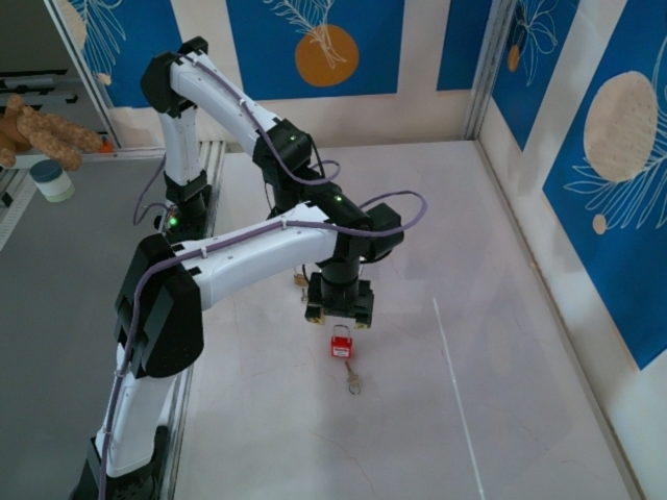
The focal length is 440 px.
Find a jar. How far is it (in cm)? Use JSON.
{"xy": [58, 182], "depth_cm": 109.8}
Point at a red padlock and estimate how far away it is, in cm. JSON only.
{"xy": [341, 347], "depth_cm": 80.7}
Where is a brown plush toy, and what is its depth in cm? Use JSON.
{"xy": [23, 138], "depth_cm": 112.2}
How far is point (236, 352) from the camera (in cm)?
85.0
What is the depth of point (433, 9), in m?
1.045
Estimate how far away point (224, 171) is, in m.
1.211
